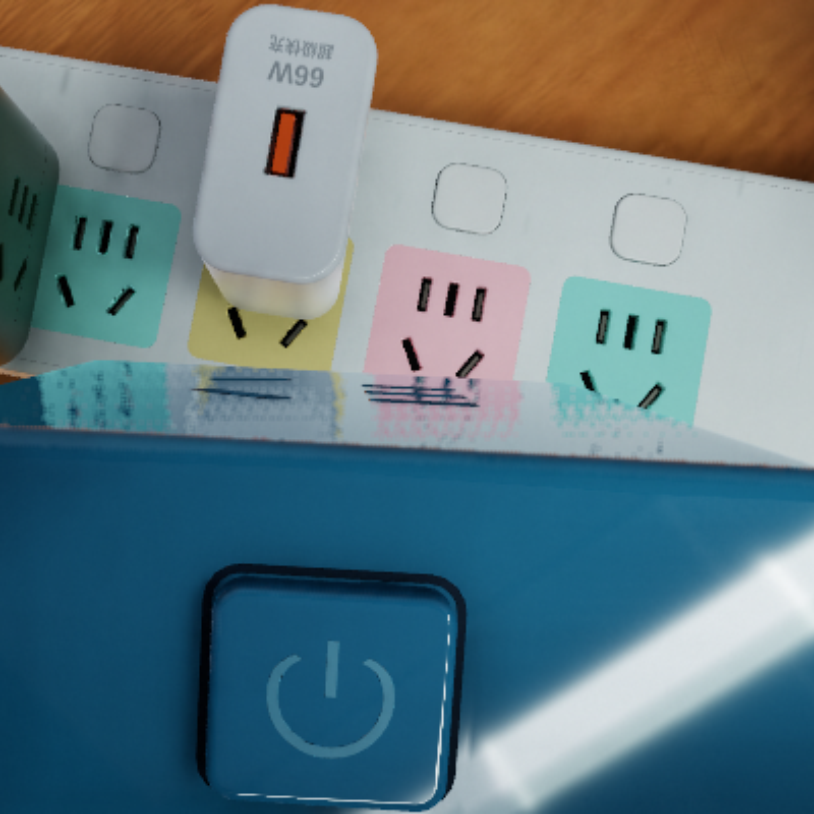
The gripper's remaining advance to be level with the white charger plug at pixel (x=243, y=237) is 11 centimeters.
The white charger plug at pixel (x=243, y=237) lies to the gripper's left.
